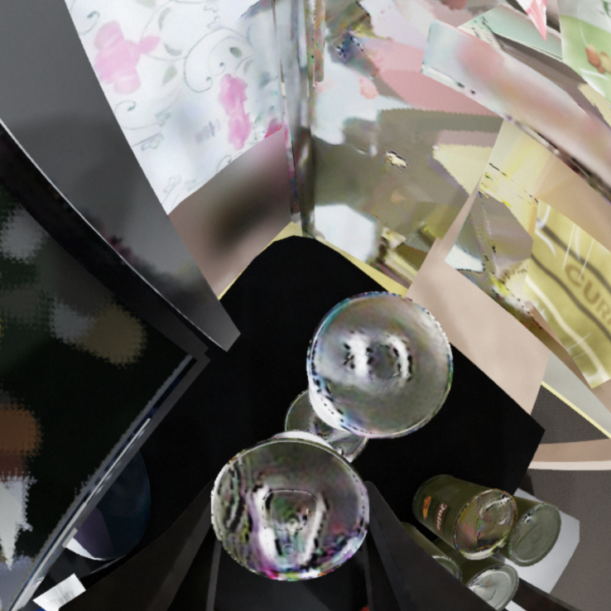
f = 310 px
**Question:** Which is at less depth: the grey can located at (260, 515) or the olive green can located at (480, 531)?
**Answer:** The grey can.

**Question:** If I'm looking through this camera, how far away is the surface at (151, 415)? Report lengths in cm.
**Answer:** 19 cm.

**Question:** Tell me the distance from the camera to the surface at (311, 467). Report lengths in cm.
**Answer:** 9 cm.

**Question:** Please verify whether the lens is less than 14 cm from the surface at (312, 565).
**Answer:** Yep.

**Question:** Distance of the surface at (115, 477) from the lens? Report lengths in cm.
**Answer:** 18 cm.

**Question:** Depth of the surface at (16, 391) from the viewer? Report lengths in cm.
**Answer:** 8 cm.

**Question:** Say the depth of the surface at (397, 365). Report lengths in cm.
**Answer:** 11 cm.

